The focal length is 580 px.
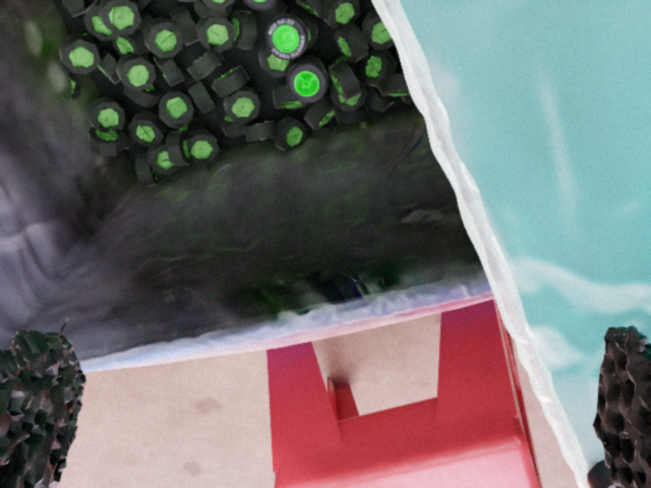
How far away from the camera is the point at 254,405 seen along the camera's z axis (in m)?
1.195

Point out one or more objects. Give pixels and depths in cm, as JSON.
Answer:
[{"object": "green hub", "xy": [282, 42], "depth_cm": 68.5}, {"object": "wheels", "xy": [130, 37], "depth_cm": 74.6}, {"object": "dark tire", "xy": [295, 68], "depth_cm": 69.7}]

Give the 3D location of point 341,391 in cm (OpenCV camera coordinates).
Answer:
(3.1, 29.1, 114.2)

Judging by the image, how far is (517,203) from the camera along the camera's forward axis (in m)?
0.158

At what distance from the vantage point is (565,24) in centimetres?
13.4

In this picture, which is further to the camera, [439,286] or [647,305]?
[439,286]

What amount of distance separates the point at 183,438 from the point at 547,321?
1203mm

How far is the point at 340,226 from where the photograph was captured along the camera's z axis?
2.000 ft

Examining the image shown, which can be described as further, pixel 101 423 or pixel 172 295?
pixel 101 423

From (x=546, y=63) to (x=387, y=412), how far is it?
0.560m

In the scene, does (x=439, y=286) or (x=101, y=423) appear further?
(x=101, y=423)

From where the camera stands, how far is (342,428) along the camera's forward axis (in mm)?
651

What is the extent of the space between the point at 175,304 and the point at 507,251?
0.450m

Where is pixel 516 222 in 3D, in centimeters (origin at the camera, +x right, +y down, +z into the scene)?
(5.3, -0.6, 16.1)

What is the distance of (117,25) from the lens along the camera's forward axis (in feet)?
2.363

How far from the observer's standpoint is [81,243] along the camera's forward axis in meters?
0.714

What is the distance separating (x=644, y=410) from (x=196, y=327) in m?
0.489

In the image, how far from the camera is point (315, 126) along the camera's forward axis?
792 mm
